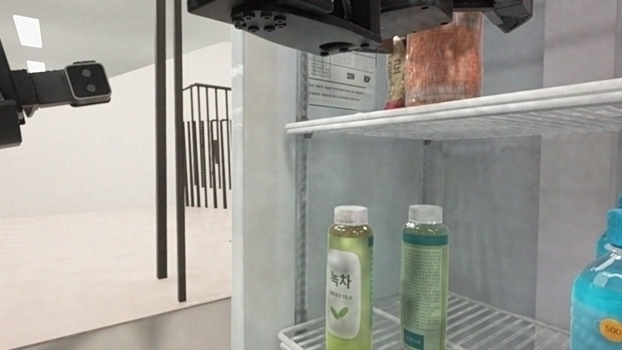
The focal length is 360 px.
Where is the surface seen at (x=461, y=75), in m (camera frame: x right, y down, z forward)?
(0.124, -0.082, 0.296)

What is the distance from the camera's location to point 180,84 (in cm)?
114.8

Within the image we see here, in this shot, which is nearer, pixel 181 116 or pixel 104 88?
pixel 104 88

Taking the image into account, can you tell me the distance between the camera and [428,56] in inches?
11.97

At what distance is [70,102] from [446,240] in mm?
474

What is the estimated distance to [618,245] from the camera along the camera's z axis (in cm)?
21.8

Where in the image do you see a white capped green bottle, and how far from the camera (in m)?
(358, 267), 0.409 m

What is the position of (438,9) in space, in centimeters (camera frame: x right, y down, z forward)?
(7.2, -9.3, 20.2)

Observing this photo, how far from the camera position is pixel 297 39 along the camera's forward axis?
17.6 cm

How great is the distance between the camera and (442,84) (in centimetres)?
29.9

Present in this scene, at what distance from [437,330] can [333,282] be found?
0.137 metres

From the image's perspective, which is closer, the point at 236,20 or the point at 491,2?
the point at 236,20

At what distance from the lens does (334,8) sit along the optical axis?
0.637ft

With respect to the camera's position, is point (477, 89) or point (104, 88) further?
point (104, 88)

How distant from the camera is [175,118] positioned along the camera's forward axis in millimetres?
1148

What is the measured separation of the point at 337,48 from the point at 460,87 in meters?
0.146

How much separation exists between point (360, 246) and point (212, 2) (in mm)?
325

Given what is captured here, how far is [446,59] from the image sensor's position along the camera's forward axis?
0.298m
